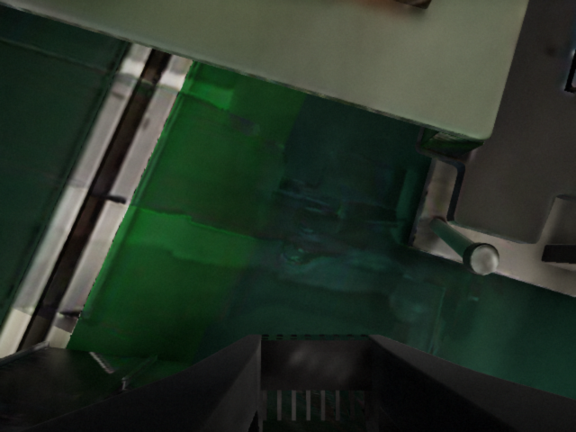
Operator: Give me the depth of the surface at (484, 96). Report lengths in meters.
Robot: 0.126 m, roughly.
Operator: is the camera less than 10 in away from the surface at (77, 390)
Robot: Yes
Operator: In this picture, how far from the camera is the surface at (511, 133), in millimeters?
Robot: I'd say 148 mm.
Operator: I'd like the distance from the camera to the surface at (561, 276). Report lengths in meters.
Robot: Roughly 0.246 m from the viewpoint.
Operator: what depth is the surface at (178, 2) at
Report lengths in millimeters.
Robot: The depth is 129 mm.
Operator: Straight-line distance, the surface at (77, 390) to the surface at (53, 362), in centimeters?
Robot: They're about 4.3 cm apart.
